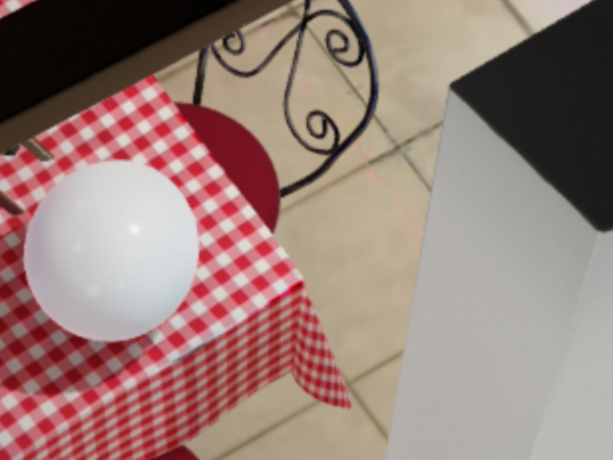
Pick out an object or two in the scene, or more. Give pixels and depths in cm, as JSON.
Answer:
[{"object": "large white balloon", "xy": [120, 231], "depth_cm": 369.4}, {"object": "iron chair", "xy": [237, 156], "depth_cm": 429.5}]

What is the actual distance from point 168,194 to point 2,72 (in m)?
1.709

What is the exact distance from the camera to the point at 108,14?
2080 millimetres

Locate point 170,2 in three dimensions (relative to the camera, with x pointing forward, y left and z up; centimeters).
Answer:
(208.7, 9.3, 15.4)

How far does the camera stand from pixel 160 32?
6.810 feet

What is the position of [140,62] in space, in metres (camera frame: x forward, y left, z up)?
(2.085, 0.113, 0.113)

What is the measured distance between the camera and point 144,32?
6.807 ft

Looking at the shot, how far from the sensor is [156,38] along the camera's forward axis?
2.074m

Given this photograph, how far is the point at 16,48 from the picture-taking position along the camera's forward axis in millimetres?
2063

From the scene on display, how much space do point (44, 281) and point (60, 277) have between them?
0.029m

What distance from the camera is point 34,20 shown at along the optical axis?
6.803 ft

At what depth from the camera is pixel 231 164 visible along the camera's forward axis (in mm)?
4287

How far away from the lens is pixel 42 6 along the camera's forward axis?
207.9 centimetres

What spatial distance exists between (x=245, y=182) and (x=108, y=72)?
220.8 centimetres
